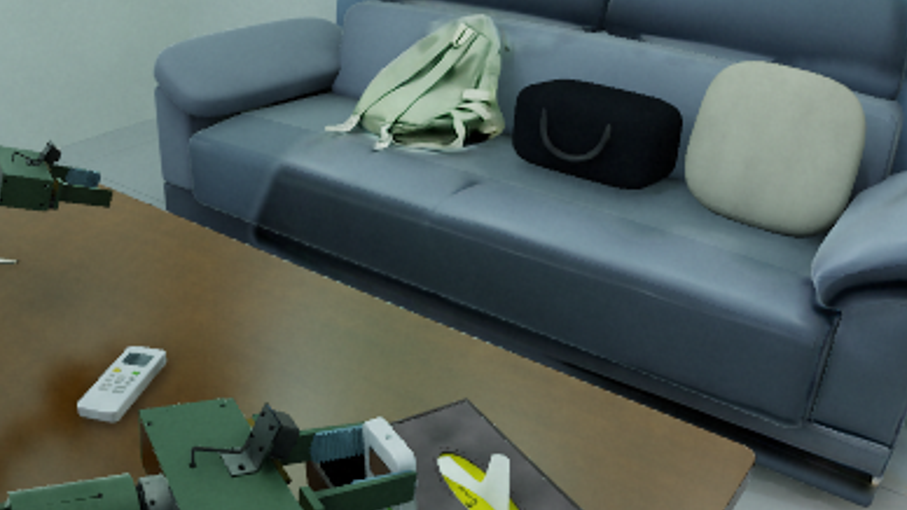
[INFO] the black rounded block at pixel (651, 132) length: 0.4 meters
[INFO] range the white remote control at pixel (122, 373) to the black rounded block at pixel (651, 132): 1.2 meters
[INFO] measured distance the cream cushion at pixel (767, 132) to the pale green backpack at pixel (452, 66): 0.8 meters
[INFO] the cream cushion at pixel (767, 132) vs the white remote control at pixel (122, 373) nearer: the white remote control
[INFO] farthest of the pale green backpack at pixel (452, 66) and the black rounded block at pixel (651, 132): the pale green backpack
